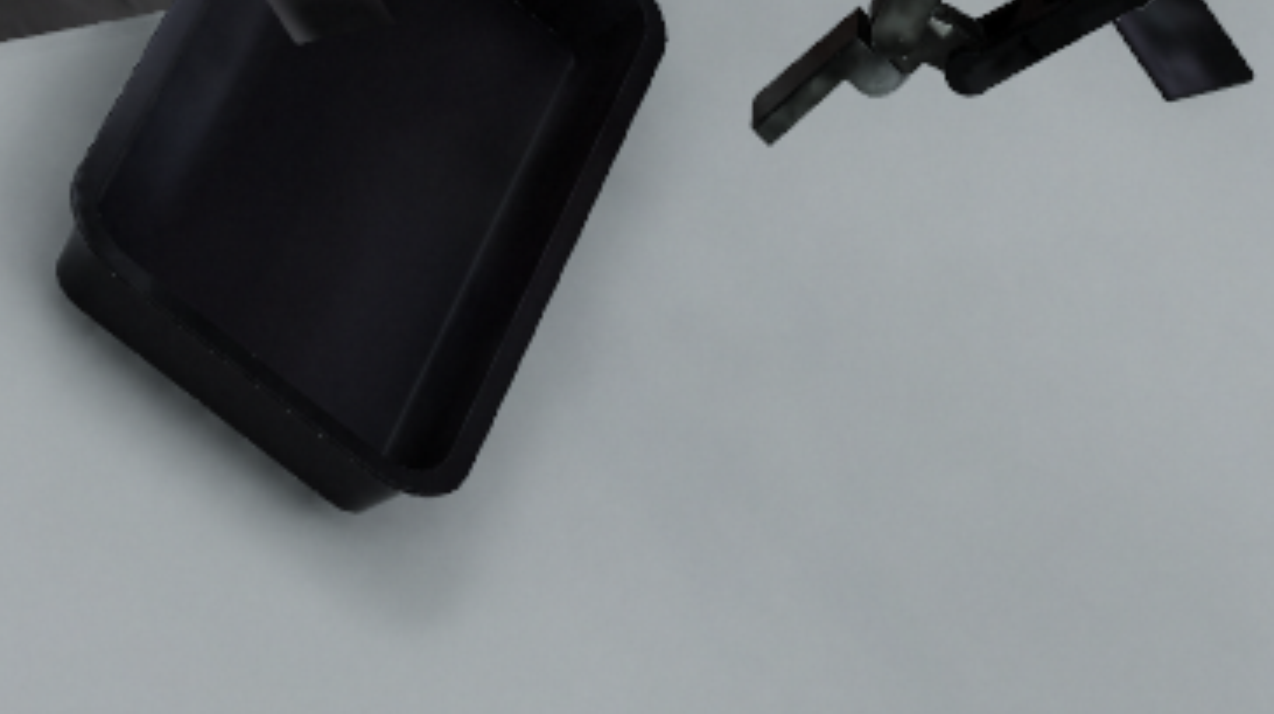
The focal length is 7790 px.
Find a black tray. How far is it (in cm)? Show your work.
Location: (460, 152)
Opposite edges: (159, 24), (570, 257)
Apparent size = sqrt((570 - 159)^2 + (257 - 24)^2) = 472 px
Real size ≈ 12.3 cm
Distance from the camera = focal length * real size / apparent size = 7790 * 12.3 / 472 = 203.0 cm
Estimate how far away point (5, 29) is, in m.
3.202
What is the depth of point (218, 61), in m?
1.958
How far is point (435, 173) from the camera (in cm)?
198.7
